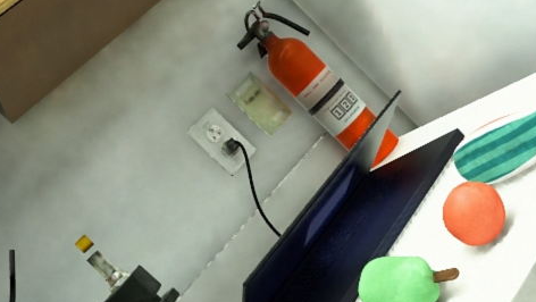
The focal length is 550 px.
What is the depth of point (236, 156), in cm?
100.9
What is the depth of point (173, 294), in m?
0.41
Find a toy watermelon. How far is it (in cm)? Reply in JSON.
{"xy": [528, 137], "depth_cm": 50.7}
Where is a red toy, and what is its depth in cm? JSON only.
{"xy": [478, 225], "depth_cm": 45.9}
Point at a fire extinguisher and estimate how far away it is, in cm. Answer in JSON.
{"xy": [301, 83], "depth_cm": 97.8}
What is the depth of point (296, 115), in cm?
106.8
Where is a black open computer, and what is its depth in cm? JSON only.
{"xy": [341, 243], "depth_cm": 75.6}
